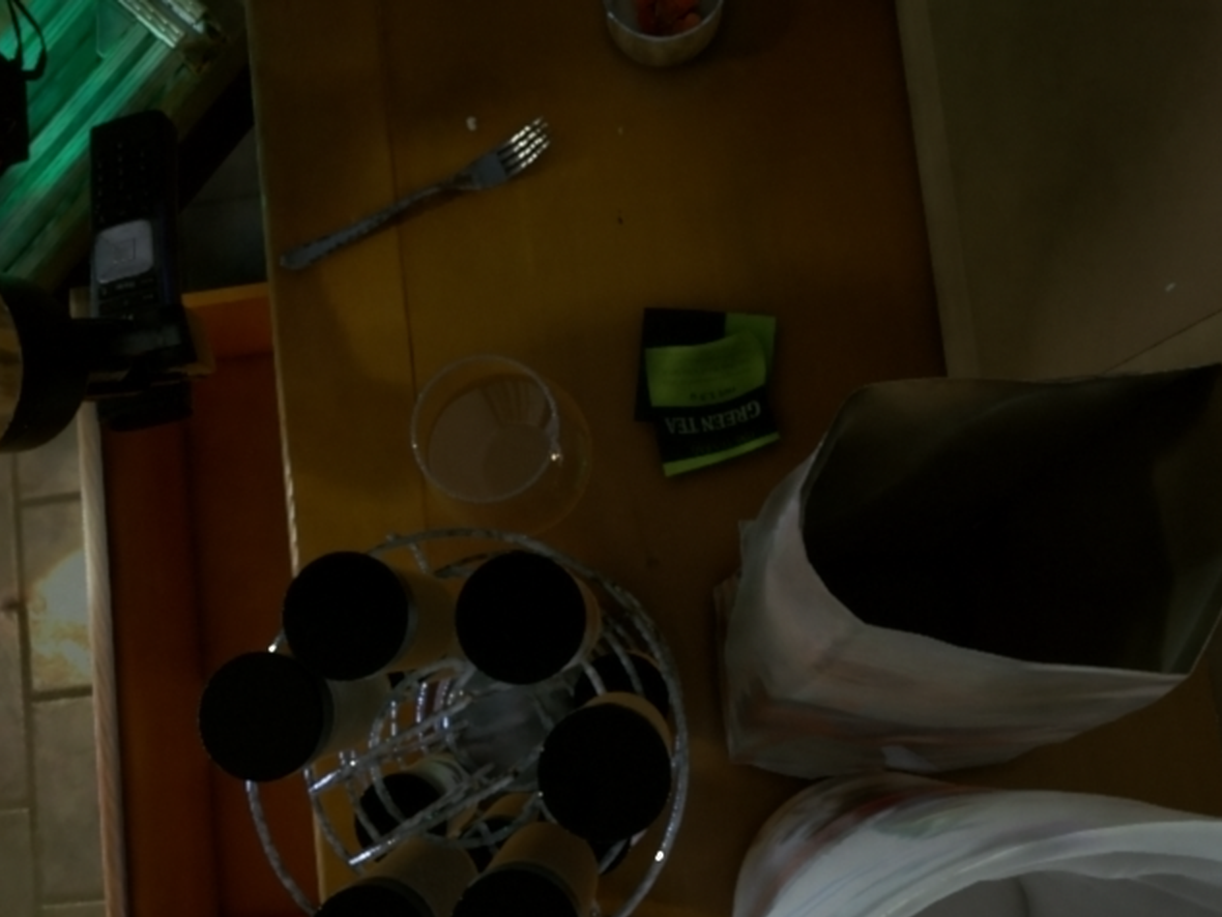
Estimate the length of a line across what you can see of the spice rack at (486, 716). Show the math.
Actual size ≈ 7.4 cm
Edge pixels: (446, 659), (470, 846)
Size in the image = sqrt((470 - 446)^2 + (846 - 659)^2) = 189 px
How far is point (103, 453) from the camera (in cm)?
72.5
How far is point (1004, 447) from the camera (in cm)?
37.7
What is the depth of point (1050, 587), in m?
0.44
